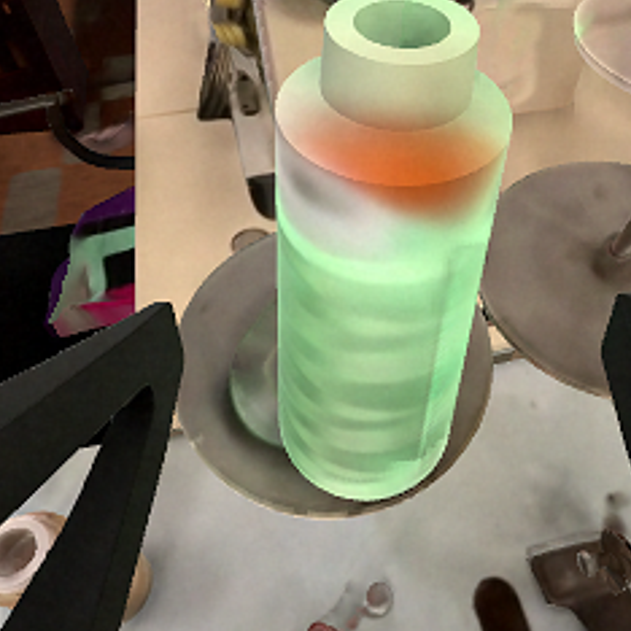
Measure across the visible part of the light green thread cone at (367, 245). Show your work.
Actual size ≈ 3.8 cm
Opposite edges: (278, 245), (488, 245)
Size in pixels = 488 − 278 = 210 px
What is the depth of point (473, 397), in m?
0.186
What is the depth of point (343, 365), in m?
0.113
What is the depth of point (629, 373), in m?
0.090
